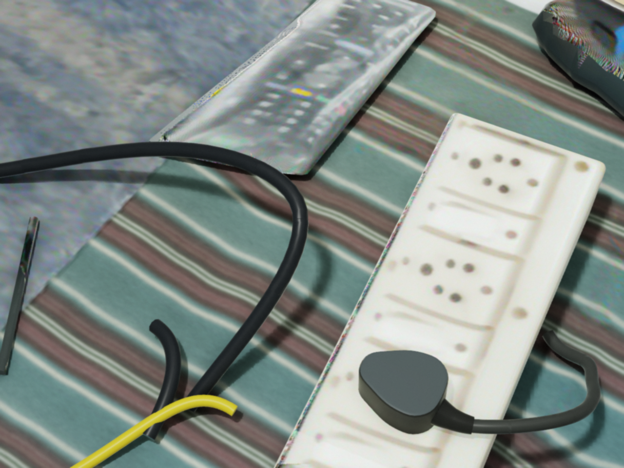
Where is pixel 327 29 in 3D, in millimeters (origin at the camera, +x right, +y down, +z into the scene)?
(9, -119, 811)

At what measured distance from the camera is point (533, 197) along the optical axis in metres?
0.71

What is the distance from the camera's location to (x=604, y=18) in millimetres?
785

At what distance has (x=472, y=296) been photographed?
0.68m

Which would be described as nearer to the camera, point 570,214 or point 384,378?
point 384,378

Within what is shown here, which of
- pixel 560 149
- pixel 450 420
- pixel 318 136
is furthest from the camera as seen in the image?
pixel 318 136

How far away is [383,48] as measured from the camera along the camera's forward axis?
2.646ft

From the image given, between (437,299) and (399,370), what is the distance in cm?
5.7

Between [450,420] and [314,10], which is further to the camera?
[314,10]

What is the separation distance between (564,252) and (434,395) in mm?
114

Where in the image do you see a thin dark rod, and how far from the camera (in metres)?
(30, 232), 0.757 metres

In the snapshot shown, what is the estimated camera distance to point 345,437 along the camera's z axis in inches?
25.34

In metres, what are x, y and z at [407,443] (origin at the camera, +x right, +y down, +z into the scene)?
(0.044, 0.096, 0.642)

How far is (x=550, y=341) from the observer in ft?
2.34

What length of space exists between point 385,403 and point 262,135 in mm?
204

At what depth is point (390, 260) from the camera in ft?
2.27

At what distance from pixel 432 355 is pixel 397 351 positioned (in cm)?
2.8

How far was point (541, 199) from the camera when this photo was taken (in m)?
0.71
